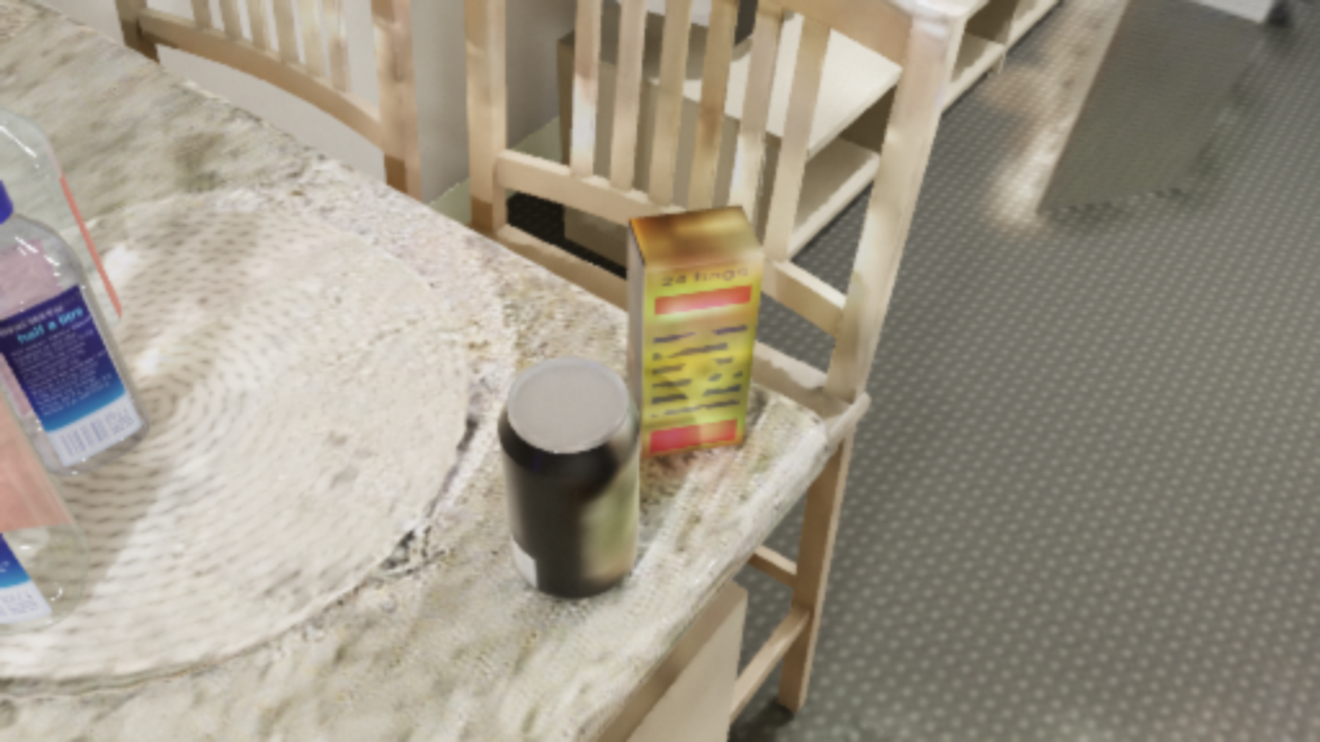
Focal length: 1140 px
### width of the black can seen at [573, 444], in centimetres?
6.3 centimeters

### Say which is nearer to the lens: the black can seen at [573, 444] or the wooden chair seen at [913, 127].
the black can

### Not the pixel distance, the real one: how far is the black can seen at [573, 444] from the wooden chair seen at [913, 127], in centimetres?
50.9 centimeters

